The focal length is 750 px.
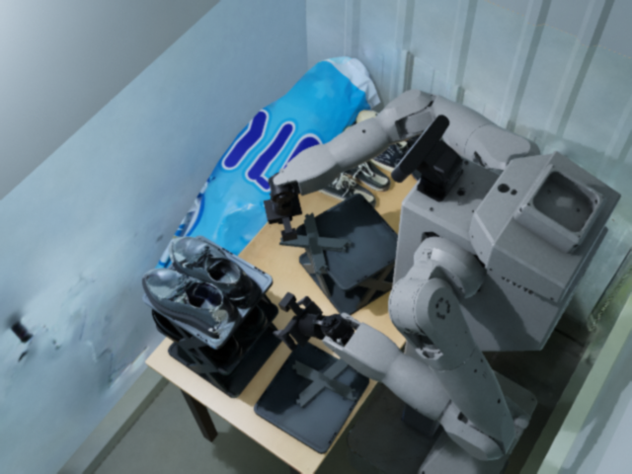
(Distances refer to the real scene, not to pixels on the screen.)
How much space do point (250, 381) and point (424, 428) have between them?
70.5 centimetres

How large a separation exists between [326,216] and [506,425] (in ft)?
2.868

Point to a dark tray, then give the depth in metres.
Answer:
(320, 434), 2.097 metres

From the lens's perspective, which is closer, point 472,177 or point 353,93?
point 472,177

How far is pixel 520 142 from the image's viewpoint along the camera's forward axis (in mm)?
1723

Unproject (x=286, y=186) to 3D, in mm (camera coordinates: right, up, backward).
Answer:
(-78, 136, -2003)

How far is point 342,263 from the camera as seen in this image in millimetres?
2207

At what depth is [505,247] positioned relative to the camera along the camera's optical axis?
1394 millimetres

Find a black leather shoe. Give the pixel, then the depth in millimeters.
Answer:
(194,311), 1878 millimeters

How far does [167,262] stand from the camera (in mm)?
2585

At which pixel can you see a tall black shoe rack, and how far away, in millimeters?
(264,349), 2244 millimeters

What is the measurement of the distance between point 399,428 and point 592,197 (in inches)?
56.18

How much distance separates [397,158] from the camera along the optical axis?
2.541 m

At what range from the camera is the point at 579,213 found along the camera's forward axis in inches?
56.63

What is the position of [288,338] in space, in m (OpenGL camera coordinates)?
(-0.071, -0.263, -1.941)

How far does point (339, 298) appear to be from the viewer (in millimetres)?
2330

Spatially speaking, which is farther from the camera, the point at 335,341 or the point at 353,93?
the point at 353,93

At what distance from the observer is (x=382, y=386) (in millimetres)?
2707

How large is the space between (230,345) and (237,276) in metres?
0.194

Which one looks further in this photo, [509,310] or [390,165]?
[390,165]
